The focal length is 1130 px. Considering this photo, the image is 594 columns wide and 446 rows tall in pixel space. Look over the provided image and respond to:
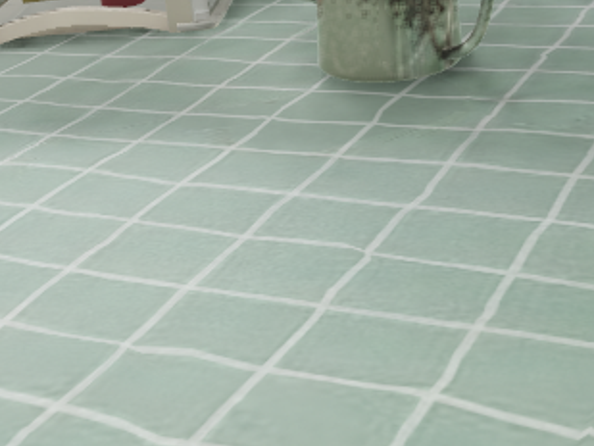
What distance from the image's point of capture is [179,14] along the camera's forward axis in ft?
2.157

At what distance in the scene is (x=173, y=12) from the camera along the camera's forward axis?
65.7cm

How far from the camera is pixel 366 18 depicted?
1.728 ft

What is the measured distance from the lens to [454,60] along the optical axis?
1.796 ft

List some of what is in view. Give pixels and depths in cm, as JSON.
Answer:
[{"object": "metal pitcher", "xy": [370, 35], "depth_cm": 52.9}]
